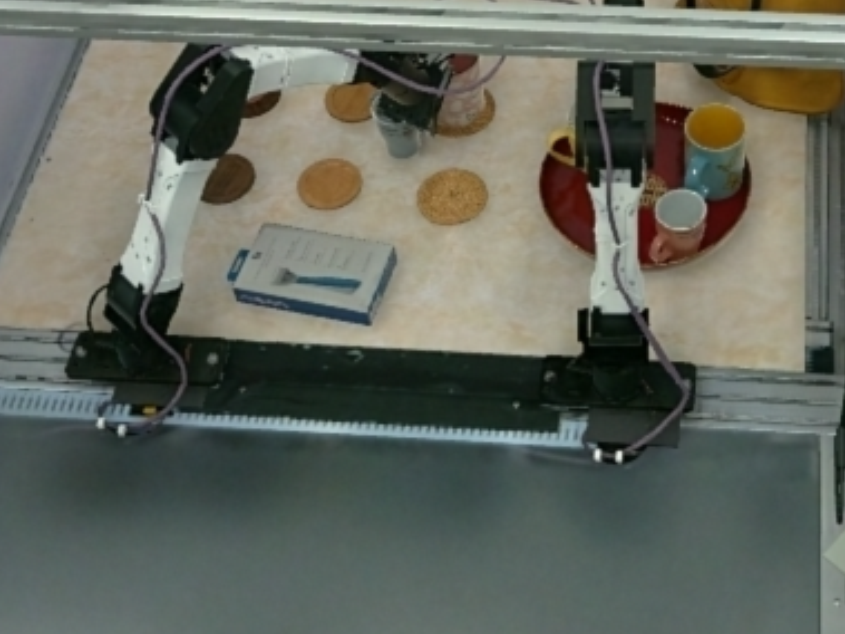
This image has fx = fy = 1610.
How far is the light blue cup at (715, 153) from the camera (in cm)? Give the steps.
Real size: about 13.8 cm
Edge pixels: (715, 103), (715, 200)
Size in the image = 200 - 103 = 97 px
Depth = focal length * real size / size in the image = 1610 * 13.8 / 97 = 229.1 cm
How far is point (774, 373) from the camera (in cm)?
210.1
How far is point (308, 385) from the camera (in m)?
2.090
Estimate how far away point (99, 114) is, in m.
2.398
